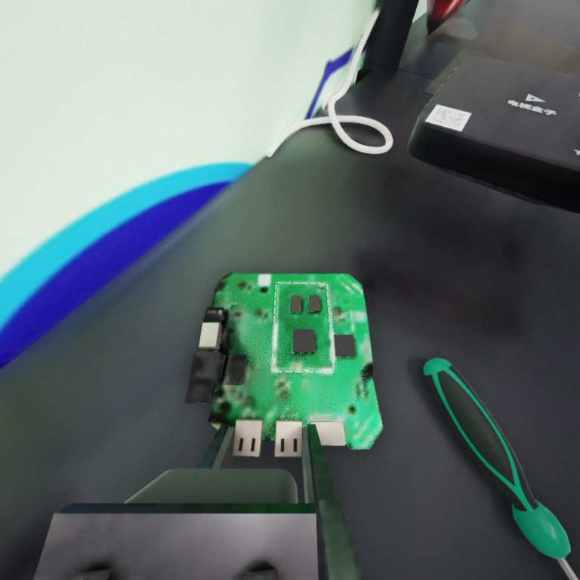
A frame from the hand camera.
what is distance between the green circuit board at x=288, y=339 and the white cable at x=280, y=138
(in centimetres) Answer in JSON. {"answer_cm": 21.2}
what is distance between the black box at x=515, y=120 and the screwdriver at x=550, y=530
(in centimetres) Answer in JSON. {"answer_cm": 20.8}
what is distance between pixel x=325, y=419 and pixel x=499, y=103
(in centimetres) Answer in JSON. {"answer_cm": 21.7}
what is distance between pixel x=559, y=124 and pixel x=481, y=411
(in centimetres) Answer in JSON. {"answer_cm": 16.5}
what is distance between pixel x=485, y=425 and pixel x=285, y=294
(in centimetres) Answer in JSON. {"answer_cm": 12.6}
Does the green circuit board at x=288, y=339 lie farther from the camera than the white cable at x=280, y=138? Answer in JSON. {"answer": false}
